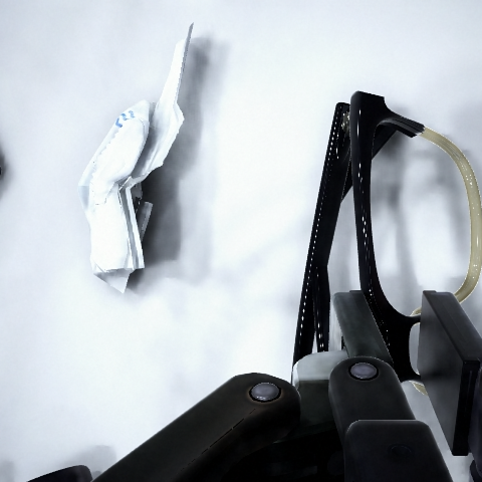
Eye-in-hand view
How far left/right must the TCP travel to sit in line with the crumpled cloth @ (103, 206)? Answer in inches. left 3.3
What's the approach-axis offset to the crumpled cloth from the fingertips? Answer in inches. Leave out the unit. 2.9
